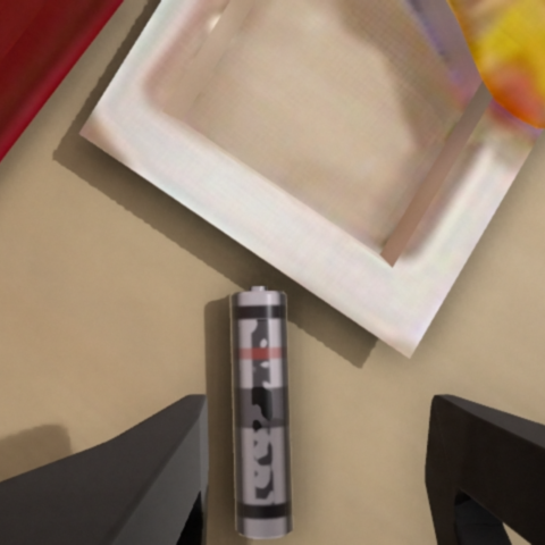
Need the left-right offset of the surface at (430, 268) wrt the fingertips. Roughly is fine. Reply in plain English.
From here, 1 inch to the right.
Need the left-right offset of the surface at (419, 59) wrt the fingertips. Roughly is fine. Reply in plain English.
From here, 1 inch to the right.
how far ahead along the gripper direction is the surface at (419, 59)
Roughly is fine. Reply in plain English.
About 2 inches, forward only.
